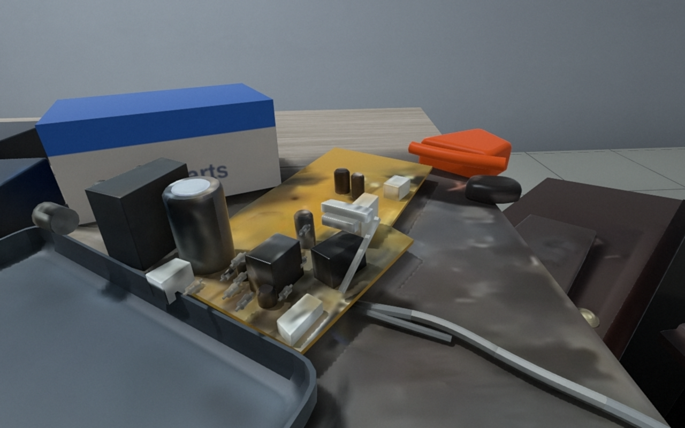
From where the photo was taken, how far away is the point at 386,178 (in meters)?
0.185

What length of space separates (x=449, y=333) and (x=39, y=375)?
0.357ft

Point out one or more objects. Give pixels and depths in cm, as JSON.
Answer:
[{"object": "yellow power board", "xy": [271, 244], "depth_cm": 11.1}]

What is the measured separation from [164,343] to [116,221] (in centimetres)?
4.0

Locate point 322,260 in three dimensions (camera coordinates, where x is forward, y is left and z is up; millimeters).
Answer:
(111, 6, -14)

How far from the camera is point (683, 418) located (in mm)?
476

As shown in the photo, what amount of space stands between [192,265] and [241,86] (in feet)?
0.405

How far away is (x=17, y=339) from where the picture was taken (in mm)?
107

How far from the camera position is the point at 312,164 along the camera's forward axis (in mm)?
202

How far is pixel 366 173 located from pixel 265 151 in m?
0.052

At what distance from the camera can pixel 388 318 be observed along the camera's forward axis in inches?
4.34

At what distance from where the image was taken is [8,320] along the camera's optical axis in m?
0.114

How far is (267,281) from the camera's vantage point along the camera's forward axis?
0.107 m

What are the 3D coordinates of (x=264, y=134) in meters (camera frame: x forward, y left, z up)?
(0.183, 0.038, 0.039)

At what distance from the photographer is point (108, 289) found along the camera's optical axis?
0.411 ft

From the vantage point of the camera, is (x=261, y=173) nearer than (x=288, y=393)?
No

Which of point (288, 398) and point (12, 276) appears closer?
point (288, 398)

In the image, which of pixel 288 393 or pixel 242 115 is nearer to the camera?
pixel 288 393
